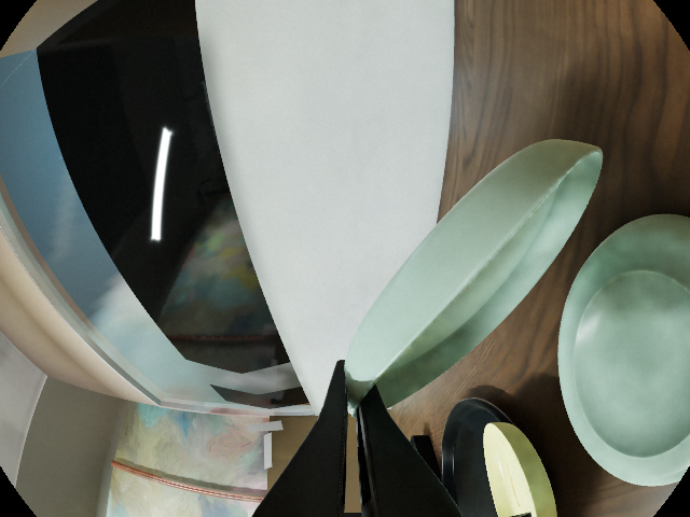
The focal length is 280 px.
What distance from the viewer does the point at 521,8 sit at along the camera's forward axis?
0.494 ft

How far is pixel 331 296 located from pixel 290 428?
3.040 feet

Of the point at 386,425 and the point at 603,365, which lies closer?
the point at 386,425

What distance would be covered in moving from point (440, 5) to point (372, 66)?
0.15m

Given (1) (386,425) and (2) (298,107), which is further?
(2) (298,107)

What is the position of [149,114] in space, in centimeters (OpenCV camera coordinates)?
(-34.9, -25.7, 36.1)

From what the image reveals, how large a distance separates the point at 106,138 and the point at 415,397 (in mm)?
1017

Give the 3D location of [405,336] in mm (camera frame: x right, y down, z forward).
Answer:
(15, 19, 66)

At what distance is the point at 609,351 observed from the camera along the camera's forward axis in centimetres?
11.6

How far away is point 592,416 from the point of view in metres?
0.12

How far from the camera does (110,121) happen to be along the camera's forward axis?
348 millimetres

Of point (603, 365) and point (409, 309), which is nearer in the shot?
point (409, 309)

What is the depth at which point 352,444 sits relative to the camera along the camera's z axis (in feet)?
3.55

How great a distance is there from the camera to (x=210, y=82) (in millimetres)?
321

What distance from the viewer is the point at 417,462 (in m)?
0.06

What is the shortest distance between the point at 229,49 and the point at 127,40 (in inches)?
8.66

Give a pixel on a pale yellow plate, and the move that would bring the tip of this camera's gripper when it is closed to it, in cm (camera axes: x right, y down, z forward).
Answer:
[512, 467], offset (18.6, 18.9, 9.3)

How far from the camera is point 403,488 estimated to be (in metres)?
0.05
